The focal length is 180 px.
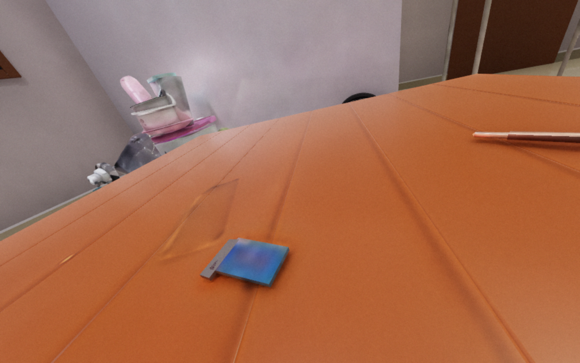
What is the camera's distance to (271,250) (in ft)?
0.227

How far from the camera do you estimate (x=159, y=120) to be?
80.0 centimetres

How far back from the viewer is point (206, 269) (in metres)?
0.069

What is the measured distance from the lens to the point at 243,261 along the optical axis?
0.068 metres

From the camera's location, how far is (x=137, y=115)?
78.7 centimetres

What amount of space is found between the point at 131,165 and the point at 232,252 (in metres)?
1.234

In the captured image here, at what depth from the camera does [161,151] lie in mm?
892

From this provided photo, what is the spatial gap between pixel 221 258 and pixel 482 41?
4.849ft

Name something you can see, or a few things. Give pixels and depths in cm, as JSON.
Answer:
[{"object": "long screwdriver", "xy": [558, 136], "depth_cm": 8.2}, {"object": "pink container", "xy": [172, 118], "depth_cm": 83.0}]

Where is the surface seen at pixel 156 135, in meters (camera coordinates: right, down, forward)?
(-0.610, -0.210, 0.835)

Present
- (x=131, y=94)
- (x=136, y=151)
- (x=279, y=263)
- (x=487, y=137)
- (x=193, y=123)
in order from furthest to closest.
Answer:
(x=136, y=151) > (x=193, y=123) > (x=131, y=94) > (x=487, y=137) > (x=279, y=263)

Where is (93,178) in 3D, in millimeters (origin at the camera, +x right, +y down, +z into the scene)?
(-896, -12, 834)

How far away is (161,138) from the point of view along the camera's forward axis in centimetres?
83.5

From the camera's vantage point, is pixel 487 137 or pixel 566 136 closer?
pixel 566 136

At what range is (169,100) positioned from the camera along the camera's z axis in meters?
0.815

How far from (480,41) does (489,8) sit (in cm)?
12.4

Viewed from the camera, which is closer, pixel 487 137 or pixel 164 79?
pixel 487 137

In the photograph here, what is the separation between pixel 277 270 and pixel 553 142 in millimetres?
137
